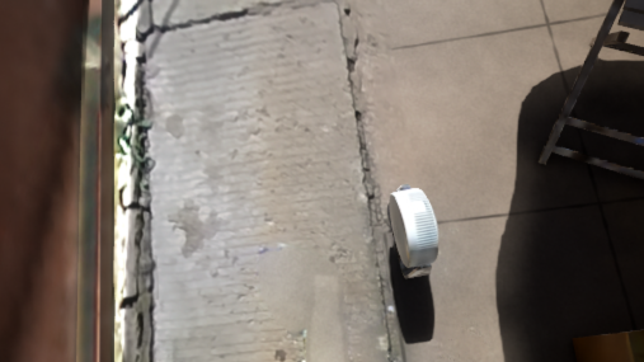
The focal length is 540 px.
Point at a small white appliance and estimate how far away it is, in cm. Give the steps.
Pixel: (421, 229)
Edge pixels: (403, 184), (426, 274)
Span in the image = √((426 − 403)² + (274 − 184)²) = 93 px
Physical span ≈ 20.6 cm
Distance from the camera = focal length × physical span / span in the image = 540 × 20.6 / 93 = 119.6 cm
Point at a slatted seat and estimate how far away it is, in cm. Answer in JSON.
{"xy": [640, 14], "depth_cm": 106.4}
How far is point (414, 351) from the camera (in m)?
1.233
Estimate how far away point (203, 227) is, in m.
1.403
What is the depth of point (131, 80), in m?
1.543
